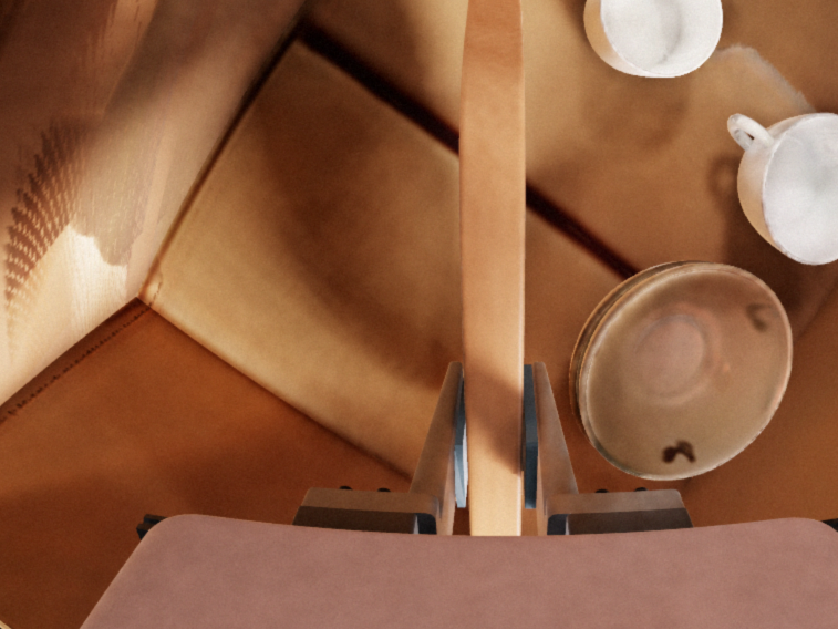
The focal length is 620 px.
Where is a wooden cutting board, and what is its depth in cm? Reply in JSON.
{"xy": [487, 261], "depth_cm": 14.3}
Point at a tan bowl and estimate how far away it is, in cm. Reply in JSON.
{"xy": [652, 402], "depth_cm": 36.7}
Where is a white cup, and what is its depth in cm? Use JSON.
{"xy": [670, 26], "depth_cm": 34.6}
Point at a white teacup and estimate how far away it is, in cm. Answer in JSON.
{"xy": [808, 181], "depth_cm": 38.4}
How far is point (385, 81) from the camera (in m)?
0.335
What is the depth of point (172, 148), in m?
0.259
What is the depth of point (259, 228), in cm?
34.3
